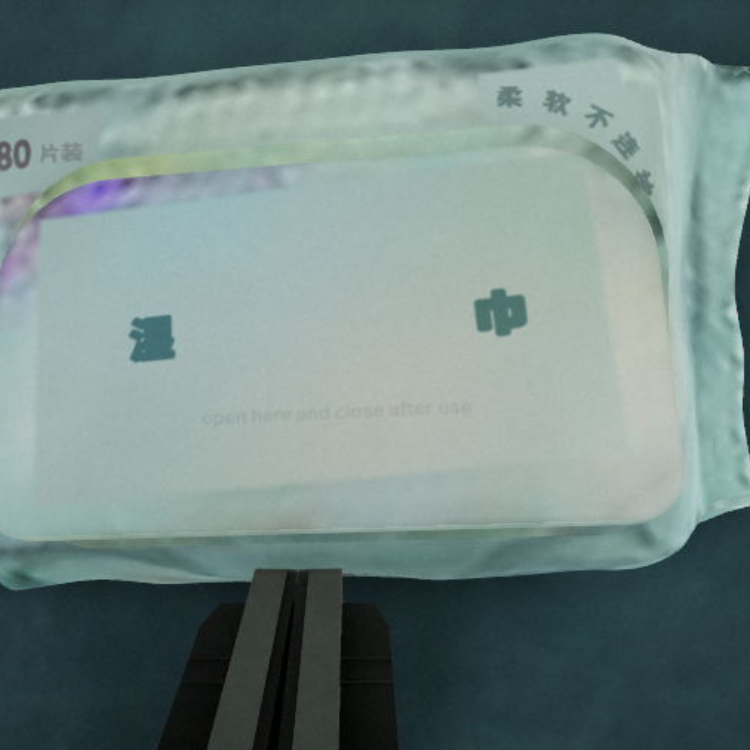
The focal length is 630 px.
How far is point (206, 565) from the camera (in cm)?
12.5
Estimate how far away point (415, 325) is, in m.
0.098
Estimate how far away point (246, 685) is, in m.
0.077
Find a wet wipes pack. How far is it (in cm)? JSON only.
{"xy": [297, 343], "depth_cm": 10.0}
